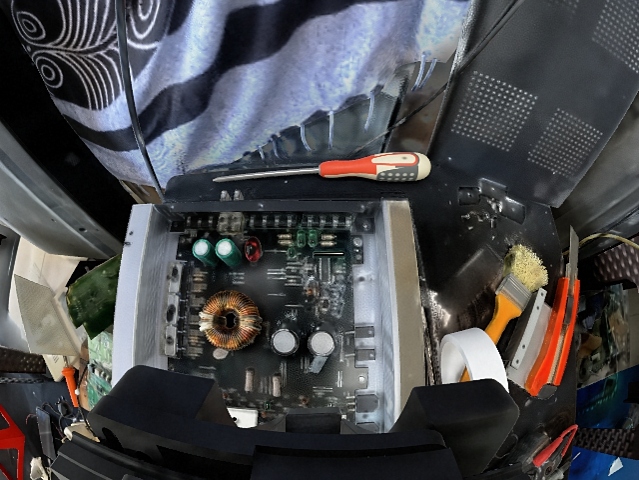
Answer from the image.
<question>Is the target, the orange utility knife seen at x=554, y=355, left or right of where the fingers are? Tell me briefly.</question>
<answer>Hmm, right.</answer>
<question>For the silver metal plate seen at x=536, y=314, what's the left/right correction for the gripper (metres)? Tell me briefly.</question>
<answer>0.217 m to the right, approximately.</answer>
<question>Tool tip moves 0.09 m along its heading. Still short of the orange utility knife afterwards?</question>
<answer>nope</answer>
